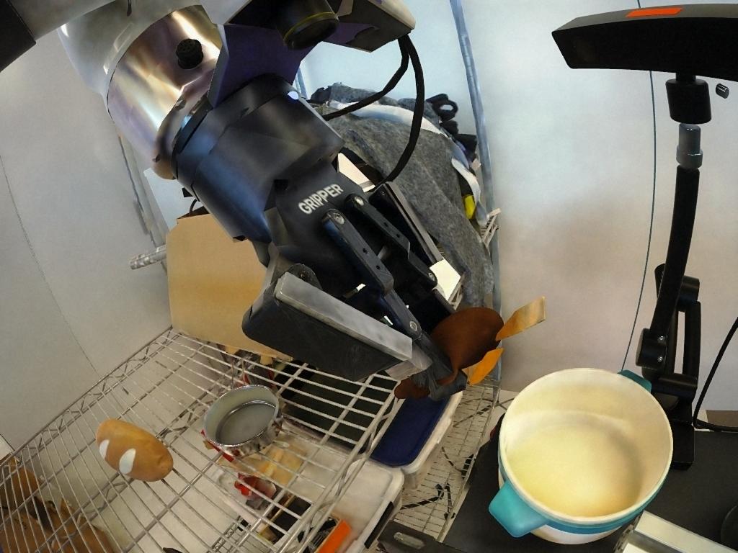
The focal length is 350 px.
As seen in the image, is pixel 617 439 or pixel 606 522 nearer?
pixel 606 522

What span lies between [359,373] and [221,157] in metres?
0.105

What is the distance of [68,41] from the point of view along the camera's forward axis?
0.109 meters

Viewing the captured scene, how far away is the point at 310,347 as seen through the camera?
124mm

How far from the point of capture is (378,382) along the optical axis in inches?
36.87

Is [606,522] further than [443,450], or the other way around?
[443,450]

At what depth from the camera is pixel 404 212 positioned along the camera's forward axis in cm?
20.2

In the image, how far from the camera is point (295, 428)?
85.7 cm

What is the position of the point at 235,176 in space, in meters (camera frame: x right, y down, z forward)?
(-0.053, -0.040, 0.127)

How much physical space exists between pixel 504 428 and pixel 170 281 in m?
0.646

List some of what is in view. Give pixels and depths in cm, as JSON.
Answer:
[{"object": "brown plush toy", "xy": [467, 328], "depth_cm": 16.4}, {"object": "round metal container", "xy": [233, 428], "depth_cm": 37.2}, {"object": "toy bread", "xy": [146, 457], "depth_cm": 28.6}]

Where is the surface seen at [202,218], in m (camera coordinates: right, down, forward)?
(-0.291, -0.101, 0.551)

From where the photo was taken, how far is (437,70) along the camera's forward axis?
78.1cm

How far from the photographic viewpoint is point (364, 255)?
0.479 ft

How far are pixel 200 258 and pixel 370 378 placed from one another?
36.4 cm

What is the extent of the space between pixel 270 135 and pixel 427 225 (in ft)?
1.609

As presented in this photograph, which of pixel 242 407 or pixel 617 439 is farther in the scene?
pixel 242 407

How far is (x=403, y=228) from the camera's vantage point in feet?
0.672
